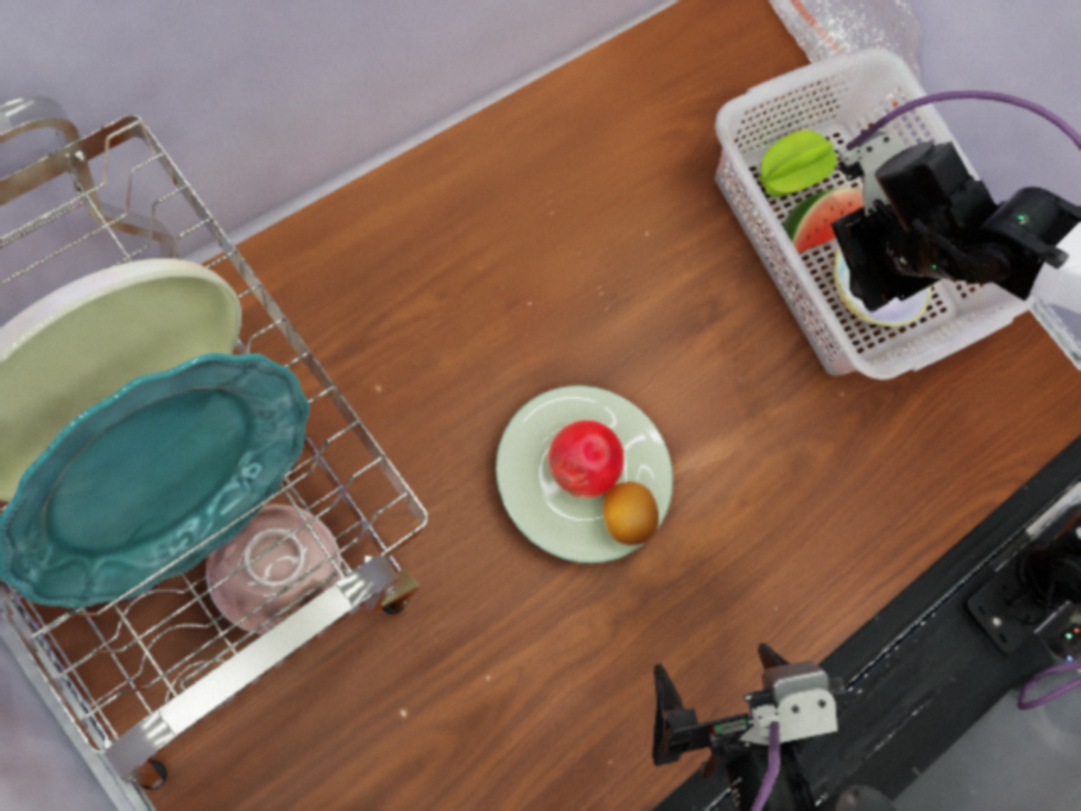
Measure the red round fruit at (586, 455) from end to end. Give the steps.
Actual size ≈ 7.7 cm
Edges: (586, 421), (586, 498)
Size in pixels = 498 - 421 = 77 px
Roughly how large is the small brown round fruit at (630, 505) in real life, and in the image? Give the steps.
Actual size ≈ 6.3 cm
Edges: (630, 481), (630, 545)
Size in pixels = 545 - 481 = 64 px
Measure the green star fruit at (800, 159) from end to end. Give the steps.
Actual size ≈ 9.4 cm
Edges: (760, 180), (834, 143)
Size in pixels = sqrt((834 - 760)^2 + (180 - 143)^2) = 83 px
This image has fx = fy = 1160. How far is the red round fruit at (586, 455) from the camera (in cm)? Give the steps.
Depth = focal length * actual size / size in pixels = 1160 * 7.7 / 77 = 116.0 cm
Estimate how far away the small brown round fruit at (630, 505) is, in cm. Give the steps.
Depth = focal length * actual size / size in pixels = 1160 * 6.3 / 64 = 114.2 cm
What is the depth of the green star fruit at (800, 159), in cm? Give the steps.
Depth = focal length * actual size / size in pixels = 1160 * 9.4 / 83 = 131.4 cm
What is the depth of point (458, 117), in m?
1.322
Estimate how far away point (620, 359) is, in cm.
126.0
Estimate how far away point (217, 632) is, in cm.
108.2
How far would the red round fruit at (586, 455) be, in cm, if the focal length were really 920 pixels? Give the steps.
Depth = focal length * actual size / size in pixels = 920 * 7.7 / 77 = 92.0 cm
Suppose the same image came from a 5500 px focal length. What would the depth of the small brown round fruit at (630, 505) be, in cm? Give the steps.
Depth = focal length * actual size / size in pixels = 5500 * 6.3 / 64 = 541.4 cm
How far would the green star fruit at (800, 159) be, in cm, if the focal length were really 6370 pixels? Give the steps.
Depth = focal length * actual size / size in pixels = 6370 * 9.4 / 83 = 721.4 cm
